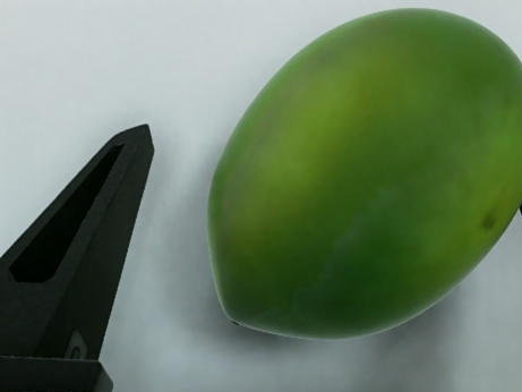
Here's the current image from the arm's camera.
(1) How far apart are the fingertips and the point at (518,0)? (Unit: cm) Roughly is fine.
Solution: 9
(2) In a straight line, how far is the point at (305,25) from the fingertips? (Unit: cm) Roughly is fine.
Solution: 5
